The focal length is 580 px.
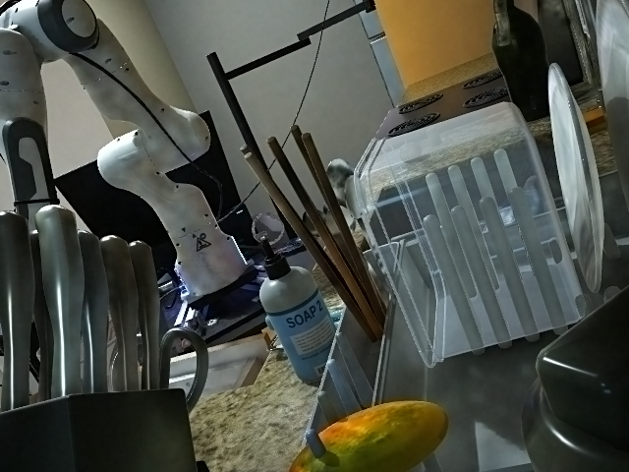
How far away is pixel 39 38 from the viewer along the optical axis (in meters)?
0.995

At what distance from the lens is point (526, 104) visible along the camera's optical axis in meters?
1.349

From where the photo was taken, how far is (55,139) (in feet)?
8.648

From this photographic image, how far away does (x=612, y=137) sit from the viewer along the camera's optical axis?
570 millimetres

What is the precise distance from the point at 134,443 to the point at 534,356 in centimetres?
34.9

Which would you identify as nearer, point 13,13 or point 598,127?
point 13,13

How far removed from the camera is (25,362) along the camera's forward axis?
36.5 centimetres

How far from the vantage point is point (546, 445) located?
18.2 cm

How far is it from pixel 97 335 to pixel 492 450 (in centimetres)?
29.7

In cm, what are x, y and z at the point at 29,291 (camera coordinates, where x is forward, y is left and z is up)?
(37.7, 18.4, -3.6)

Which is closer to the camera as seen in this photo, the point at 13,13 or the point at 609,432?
the point at 609,432

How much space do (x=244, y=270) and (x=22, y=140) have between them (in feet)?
1.884

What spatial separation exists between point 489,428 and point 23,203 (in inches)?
30.00

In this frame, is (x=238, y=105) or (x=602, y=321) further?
(x=238, y=105)

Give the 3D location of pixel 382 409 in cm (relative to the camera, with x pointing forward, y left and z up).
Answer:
(39.0, -4.6, -11.6)

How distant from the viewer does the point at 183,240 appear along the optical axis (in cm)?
129.0

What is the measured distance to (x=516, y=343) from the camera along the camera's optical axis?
21.73 inches

